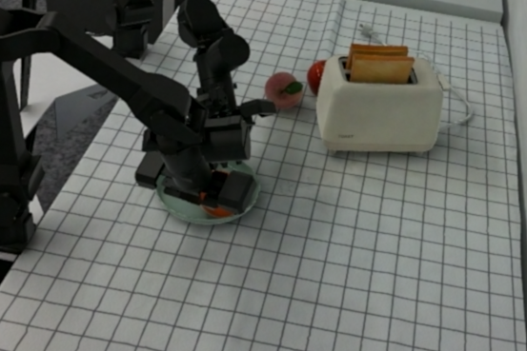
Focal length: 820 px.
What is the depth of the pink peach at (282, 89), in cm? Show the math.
Actual size ≈ 7.6 cm
Edge pixels: (269, 77), (296, 103)
Apparent size = √((296 − 269)² + (103 − 77)²) = 37 px
Distance = focal length × actual size / apparent size = 820 × 7.6 / 37 = 168.4 cm
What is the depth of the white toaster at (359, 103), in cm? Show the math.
Actual size ≈ 25.0 cm
Edge pixels: (315, 103), (442, 105)
Apparent size = √((442 − 315)² + (105 − 103)²) = 127 px
Distance = focal length × actual size / apparent size = 820 × 25.0 / 127 = 161.4 cm
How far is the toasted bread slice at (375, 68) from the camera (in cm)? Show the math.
Actual size ≈ 11.2 cm
Edge pixels: (351, 68), (410, 70)
Apparent size = √((410 − 351)² + (70 − 68)²) = 59 px
Distance = focal length × actual size / apparent size = 820 × 11.2 / 59 = 155.7 cm
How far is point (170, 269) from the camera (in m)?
1.291
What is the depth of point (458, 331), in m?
1.271
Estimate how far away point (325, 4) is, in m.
2.098
